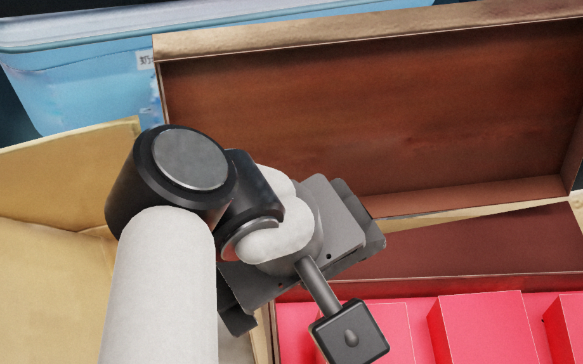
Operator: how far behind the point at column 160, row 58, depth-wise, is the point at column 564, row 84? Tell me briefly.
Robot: Just about 14 centimetres.
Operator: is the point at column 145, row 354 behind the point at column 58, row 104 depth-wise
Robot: no
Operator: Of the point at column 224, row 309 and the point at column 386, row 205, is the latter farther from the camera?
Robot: yes
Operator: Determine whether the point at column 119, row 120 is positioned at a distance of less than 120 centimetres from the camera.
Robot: yes
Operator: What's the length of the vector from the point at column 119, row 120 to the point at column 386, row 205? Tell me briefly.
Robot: They're about 30 centimetres apart.
